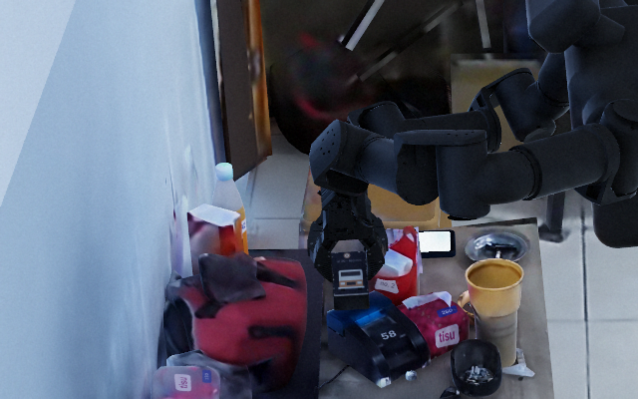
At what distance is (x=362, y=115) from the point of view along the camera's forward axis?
4443mm

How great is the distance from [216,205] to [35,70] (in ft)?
4.373

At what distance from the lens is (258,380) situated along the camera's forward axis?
15.270 ft

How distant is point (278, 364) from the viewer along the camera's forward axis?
4.644 m

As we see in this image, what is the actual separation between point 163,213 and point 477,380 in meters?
0.909

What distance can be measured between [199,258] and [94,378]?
764 mm

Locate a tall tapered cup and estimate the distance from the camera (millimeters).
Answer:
(489, 277), 4230 millimeters

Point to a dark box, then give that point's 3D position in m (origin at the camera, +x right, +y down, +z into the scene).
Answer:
(355, 302), at (0.061, 0.173, 4.179)

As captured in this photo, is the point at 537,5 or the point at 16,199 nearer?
the point at 16,199

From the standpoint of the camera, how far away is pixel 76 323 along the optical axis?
3.939 m

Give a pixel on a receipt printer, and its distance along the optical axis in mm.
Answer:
(373, 334), 4237 mm

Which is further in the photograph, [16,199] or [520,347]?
[520,347]

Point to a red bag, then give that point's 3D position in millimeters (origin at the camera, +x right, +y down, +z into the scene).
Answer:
[239,292], at (-151, 177, 4747)

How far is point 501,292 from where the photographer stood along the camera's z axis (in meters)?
4.143

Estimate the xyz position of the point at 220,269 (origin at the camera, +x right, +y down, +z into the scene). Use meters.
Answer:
(-0.188, 0.135, 4.792)

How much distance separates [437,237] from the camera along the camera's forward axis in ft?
15.110

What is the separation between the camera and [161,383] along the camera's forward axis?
14.888ft

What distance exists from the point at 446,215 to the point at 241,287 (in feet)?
2.970

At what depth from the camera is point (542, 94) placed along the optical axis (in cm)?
443.9

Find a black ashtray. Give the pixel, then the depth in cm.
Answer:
(486, 365), 421.4 cm

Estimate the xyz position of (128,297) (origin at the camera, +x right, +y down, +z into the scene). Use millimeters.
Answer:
(-338, 174, 4421)

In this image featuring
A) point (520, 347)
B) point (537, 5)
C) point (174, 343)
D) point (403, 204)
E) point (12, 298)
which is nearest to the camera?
point (12, 298)
